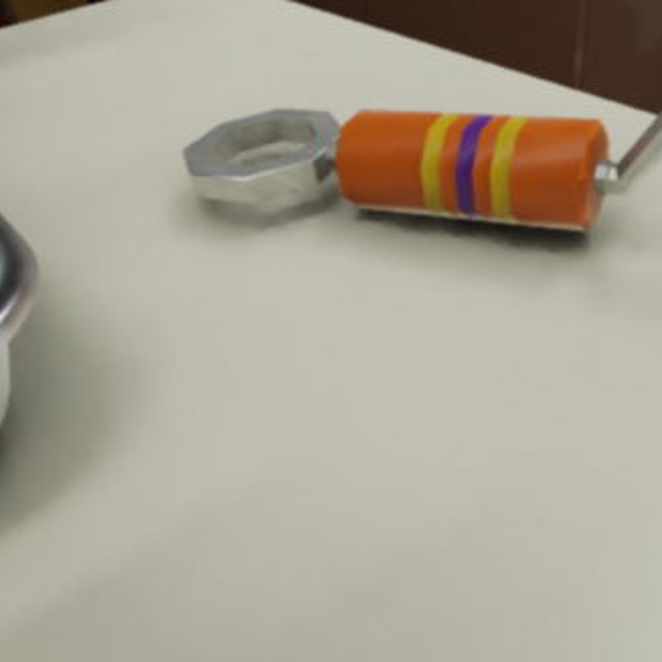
How far is the orange resistor at (375, 156) beyond point (130, 517) as seen from the camera, in centimeters? 3.6 centimeters more distance.
I want the one farther from the camera, point (476, 3) or point (640, 164). Point (476, 3), it's more distant.
What's the distance from my viewpoint to point (529, 282), in centimeters? Looks like 11.4 centimeters.
Find the depth of point (41, 474). I need it in centimeters. Close to 9.7 centimeters.
How far apart are point (41, 474) and the orange resistor at (375, 156) in real space, point to point, in centimeters? Straight line: 7.1 centimeters.
What distance is point (430, 268) from the camera at, in centimeters? Roughly 12.1 centimeters.
What distance separates point (430, 268) from point (476, 3), in centimeters? It comes to 122.6 centimeters.
